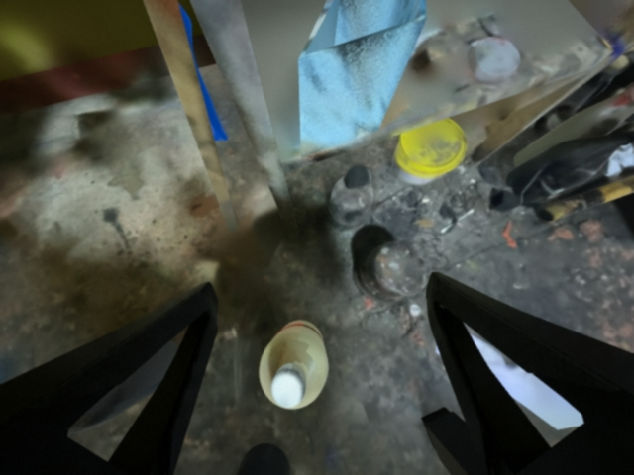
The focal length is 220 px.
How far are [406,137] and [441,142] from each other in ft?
0.181

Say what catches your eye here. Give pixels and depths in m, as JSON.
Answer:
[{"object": "pale disc", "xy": [487, 62], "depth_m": 0.191}, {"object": "beige board", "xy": [182, 64], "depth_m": 0.121}, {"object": "light blue container", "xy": [361, 94], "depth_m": 0.135}, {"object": "dark grey container", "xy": [399, 265], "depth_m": 0.286}]

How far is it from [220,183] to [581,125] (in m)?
0.485

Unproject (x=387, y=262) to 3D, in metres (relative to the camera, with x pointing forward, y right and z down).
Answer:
(0.287, 0.092, 0.033)

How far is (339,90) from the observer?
0.408 ft

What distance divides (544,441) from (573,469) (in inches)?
1.05

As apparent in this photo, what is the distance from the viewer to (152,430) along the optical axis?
0.070 meters

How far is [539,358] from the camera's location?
0.048 metres

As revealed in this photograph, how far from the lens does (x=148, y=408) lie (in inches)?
2.92

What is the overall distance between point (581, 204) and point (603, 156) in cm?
11.0

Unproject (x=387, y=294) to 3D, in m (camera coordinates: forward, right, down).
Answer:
(0.320, 0.102, 0.082)

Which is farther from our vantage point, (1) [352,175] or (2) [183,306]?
(1) [352,175]

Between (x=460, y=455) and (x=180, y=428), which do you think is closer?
(x=180, y=428)

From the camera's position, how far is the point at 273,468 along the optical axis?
26.0 centimetres

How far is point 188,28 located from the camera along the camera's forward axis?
28.0 cm

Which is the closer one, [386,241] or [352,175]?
[352,175]

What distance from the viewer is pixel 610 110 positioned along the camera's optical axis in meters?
0.282

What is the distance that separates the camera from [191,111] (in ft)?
0.485
